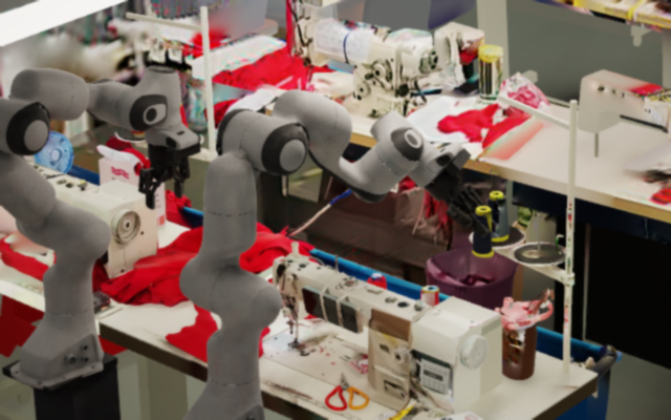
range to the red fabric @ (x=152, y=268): 16 feet
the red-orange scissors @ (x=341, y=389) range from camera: 15 feet
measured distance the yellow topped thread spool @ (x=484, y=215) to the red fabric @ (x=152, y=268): 3 feet
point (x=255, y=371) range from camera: 14 feet
